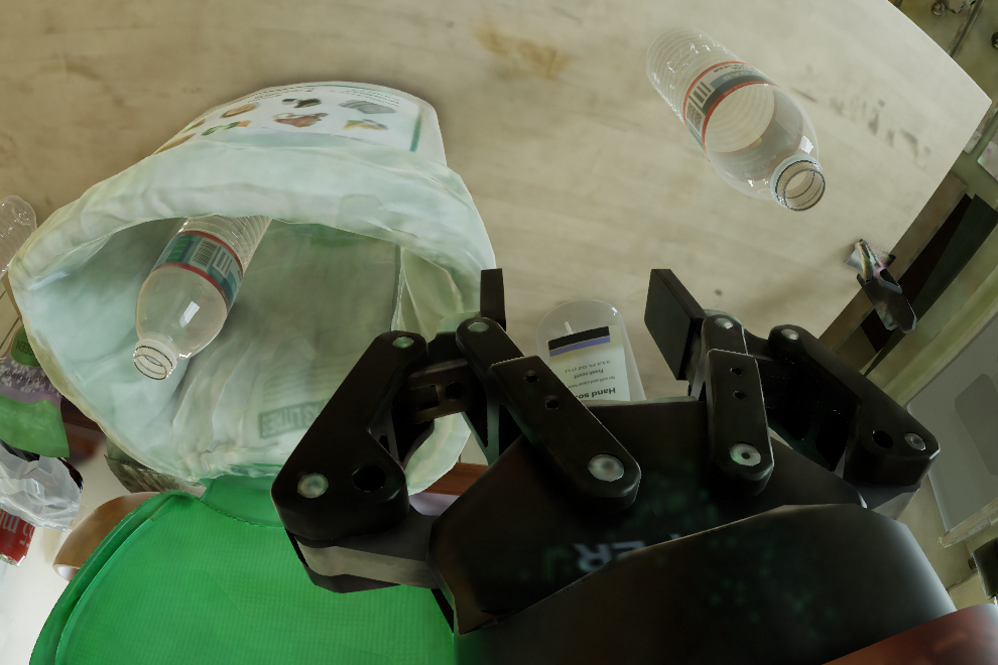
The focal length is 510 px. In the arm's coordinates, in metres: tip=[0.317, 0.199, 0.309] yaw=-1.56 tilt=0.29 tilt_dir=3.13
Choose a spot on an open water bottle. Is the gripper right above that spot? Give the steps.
Open water bottle: at (214, 271)
Going straight down, the gripper lands at: (521, 71)
Error right in the image ≈ -0.203 m
Error up in the image ≈ -0.068 m
Image right, in the arm's axes = (cos(yaw), sin(yaw)) = (cos(-1.56), sin(-1.56)) = (0.011, -1.000)
Image up, in the arm's axes = (-sin(yaw), cos(yaw)) = (1.000, 0.011)
Move = error right * image right + error up * image up = -0.203 * (0.011, -1.000) + (-0.068) * (1.000, 0.011) = (-0.070, 0.202) m
New position = tip + move = (0.317, 0.199) + (-0.070, 0.202) = (0.247, 0.401) m
Length of the move = sqrt((-0.070)^2 + 0.202^2) = 0.214 m
Lined up (within 0.02 m)? 0.214 >= 0.02, so no
